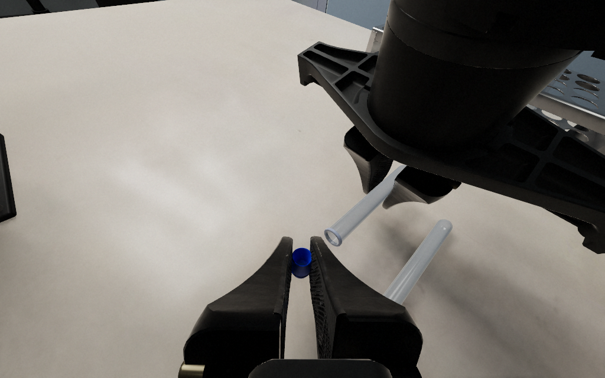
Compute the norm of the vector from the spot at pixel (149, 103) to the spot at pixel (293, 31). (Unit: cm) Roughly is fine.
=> roughly 38 centimeters
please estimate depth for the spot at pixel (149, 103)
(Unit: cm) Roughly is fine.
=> roughly 27 centimeters
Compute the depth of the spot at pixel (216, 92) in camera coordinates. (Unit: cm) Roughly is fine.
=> roughly 30 centimeters
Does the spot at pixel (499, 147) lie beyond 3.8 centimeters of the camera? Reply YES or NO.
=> YES
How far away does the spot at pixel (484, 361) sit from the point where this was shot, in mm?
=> roughly 137 millimeters
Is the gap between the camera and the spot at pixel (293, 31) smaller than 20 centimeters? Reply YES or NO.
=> NO
